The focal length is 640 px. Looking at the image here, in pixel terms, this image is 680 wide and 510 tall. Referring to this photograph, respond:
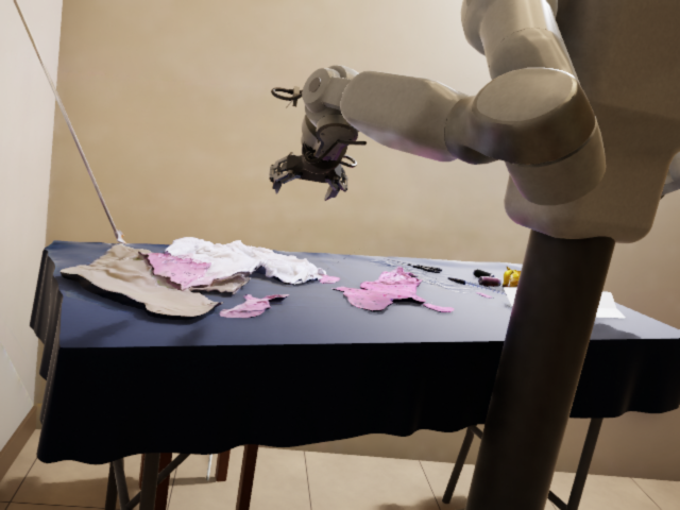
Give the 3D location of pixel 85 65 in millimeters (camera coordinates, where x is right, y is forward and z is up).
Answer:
(-724, 1828, 540)

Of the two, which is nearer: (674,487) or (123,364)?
(123,364)

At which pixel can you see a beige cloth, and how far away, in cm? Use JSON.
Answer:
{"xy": [133, 281], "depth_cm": 116.6}

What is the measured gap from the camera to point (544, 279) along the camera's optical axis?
3.277 feet

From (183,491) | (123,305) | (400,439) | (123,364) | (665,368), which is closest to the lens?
(123,364)

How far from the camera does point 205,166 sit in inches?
75.81

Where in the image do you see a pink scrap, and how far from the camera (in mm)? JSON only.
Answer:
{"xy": [252, 303], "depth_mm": 1158}

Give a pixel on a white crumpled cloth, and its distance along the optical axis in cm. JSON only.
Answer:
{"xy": [268, 264], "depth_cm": 139.5}

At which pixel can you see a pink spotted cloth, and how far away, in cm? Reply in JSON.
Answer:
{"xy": [368, 299], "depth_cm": 129.9}

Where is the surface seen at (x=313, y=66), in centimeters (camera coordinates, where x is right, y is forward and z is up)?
(-7.7, 190.9, 56.1)

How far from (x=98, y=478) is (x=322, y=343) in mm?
1146

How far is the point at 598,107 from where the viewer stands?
85.5 centimetres

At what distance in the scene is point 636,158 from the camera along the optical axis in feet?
3.083

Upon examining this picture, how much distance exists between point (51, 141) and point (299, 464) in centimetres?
123.9

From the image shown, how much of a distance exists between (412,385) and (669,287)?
58.36 inches

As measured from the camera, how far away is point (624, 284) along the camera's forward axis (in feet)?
7.148

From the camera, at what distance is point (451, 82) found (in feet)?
6.463

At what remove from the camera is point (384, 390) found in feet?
3.632

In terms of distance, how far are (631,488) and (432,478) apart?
742 mm

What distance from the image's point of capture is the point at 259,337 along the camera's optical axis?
39.94 inches

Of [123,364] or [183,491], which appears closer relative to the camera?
[123,364]
